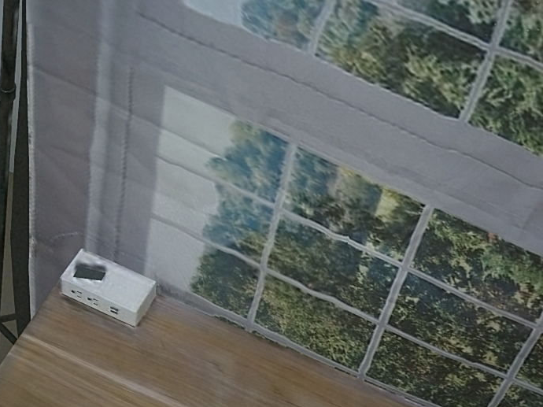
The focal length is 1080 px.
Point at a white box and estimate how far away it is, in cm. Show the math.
Location: (130, 304)
Edge pixels: (66, 268), (148, 306)
Size in pixels = √((148 - 66)² + (306 - 268)²) = 90 px
Actual size ≈ 14.5 cm
Distance = focal length × actual size / size in pixels = 1080 × 14.5 / 90 = 174.0 cm
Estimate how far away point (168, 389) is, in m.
1.679
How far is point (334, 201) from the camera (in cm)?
150.1
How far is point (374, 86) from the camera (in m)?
1.336
